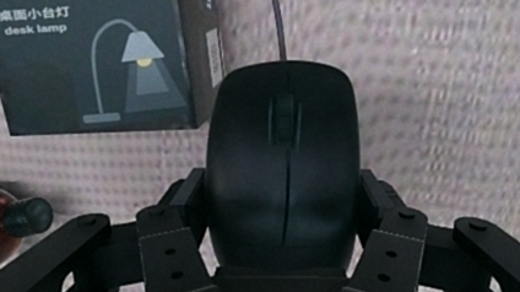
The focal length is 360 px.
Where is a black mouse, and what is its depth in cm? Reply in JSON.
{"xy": [297, 133], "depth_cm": 12.6}
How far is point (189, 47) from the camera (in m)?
0.196
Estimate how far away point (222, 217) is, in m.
0.130
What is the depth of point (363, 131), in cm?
27.2
